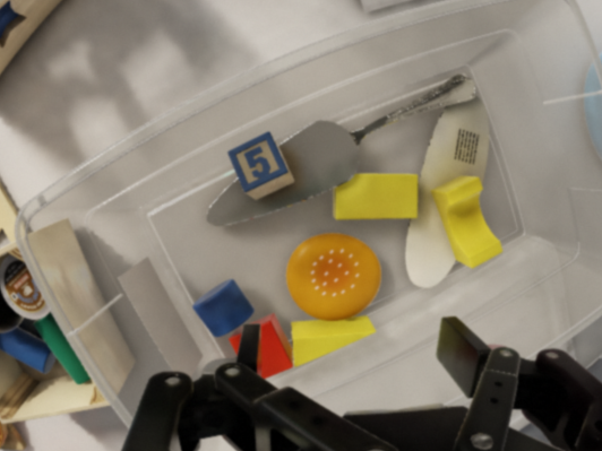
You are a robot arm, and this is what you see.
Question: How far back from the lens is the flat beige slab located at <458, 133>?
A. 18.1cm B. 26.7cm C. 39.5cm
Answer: B

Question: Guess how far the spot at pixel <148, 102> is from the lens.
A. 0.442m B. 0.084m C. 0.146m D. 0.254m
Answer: D

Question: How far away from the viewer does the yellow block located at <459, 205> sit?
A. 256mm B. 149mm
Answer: A

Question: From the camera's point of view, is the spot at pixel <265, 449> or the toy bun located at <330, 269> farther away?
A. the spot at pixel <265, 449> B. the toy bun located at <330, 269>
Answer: B

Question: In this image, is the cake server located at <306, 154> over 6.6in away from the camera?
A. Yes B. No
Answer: A

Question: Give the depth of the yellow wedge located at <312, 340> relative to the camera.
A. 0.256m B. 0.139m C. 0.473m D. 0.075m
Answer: A

